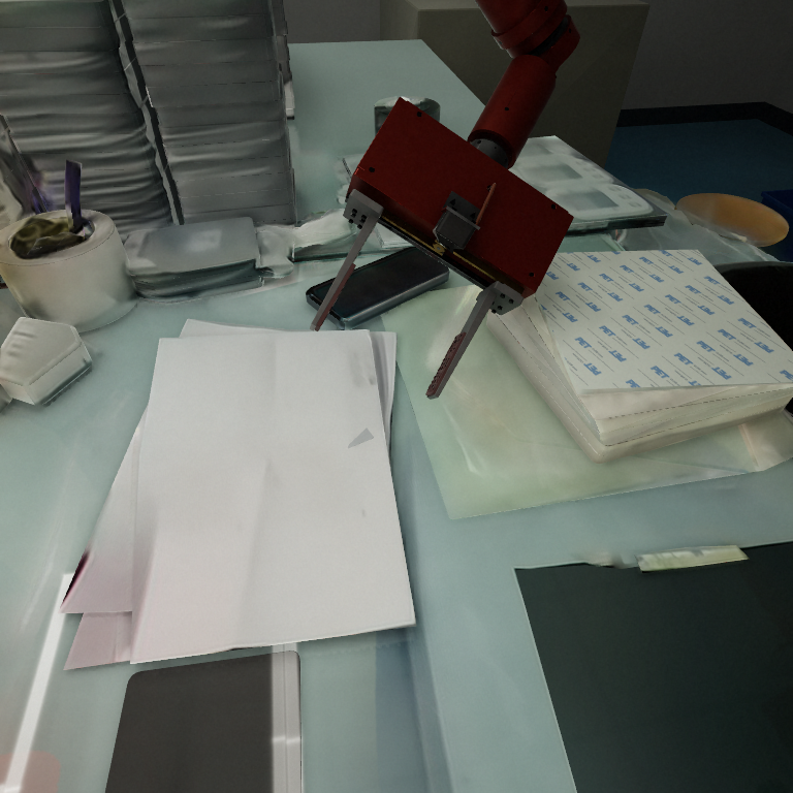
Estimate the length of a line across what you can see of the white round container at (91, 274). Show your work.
True size ≈ 11.6 cm
Opposite edges: (8, 286), (115, 226)
Size in the image = √((115 - 8)² + (286 - 226)²) = 123 px
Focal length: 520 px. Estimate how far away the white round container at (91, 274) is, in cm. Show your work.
Distance = focal length × true size / size in the image = 520 × 11.6 / 123 = 49.0 cm
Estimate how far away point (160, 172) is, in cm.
63.4
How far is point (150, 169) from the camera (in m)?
0.607
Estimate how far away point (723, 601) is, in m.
0.346
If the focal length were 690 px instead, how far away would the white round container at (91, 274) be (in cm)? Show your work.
Distance = focal length × true size / size in the image = 690 × 11.6 / 123 = 65.1 cm
